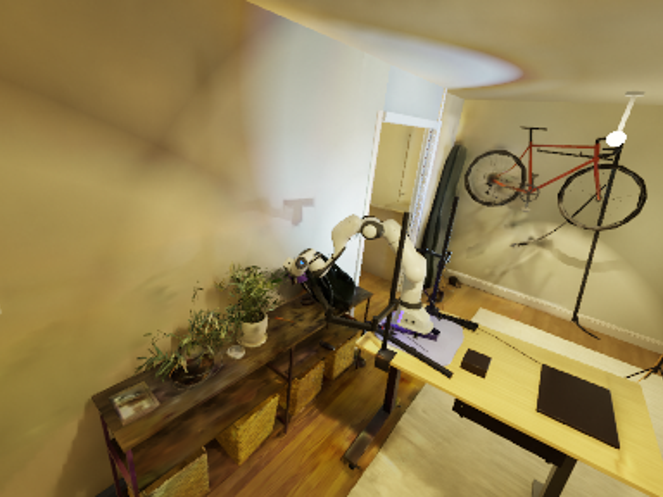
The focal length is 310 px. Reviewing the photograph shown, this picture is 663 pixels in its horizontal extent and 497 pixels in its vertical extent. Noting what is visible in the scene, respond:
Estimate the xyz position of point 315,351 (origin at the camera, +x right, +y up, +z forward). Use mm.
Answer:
(-124, -732, 2246)

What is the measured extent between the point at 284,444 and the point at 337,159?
1.96m

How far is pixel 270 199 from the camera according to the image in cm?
184.8

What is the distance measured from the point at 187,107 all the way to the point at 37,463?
161.2 centimetres

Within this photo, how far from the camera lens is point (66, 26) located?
3.147 ft

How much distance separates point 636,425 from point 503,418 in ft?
1.83

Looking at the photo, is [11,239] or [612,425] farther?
[612,425]

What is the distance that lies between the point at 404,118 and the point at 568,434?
7.992 feet

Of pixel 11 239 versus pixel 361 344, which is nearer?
pixel 11 239

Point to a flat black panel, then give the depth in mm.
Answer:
(599, 423), 1304 mm

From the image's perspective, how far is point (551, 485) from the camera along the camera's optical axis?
67.66 inches

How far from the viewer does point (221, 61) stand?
54.21 inches

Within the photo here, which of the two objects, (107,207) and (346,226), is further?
(346,226)

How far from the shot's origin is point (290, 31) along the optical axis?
1614mm

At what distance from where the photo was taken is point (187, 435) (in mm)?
1535

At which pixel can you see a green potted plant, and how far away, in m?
(256, 327), 1.695 m

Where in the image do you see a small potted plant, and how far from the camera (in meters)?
[189,352], 1.499 meters

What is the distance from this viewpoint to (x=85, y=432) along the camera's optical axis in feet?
4.57

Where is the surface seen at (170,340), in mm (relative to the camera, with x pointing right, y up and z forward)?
(-837, -475, 1597)

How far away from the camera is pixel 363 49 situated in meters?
2.04
